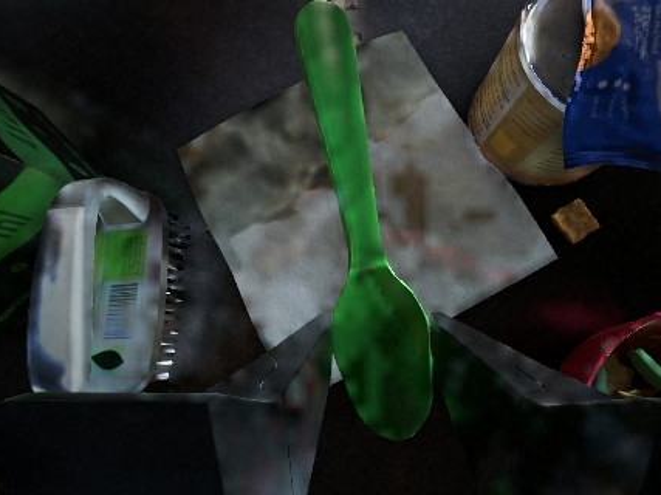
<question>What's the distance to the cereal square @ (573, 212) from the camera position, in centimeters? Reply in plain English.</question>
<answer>In this image, the depth of the cereal square @ (573, 212) is roughly 17.4 cm.</answer>
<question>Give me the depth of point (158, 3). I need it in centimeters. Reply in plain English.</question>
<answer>Point (158, 3) appears at a camera distance of 22.8 cm.</answer>
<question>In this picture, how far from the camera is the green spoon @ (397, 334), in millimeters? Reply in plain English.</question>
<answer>Seen from the camera, the green spoon @ (397, 334) lies at a depth of 109 mm.</answer>
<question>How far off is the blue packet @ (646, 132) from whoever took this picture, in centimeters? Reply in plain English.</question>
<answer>Seen from the camera, the blue packet @ (646, 132) lies at a depth of 11.0 cm.</answer>
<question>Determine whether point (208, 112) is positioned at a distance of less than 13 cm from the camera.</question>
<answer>No.</answer>
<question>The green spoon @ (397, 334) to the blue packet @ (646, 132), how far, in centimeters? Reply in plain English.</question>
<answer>The distance of the green spoon @ (397, 334) from the blue packet @ (646, 132) is about 11.7 cm.</answer>
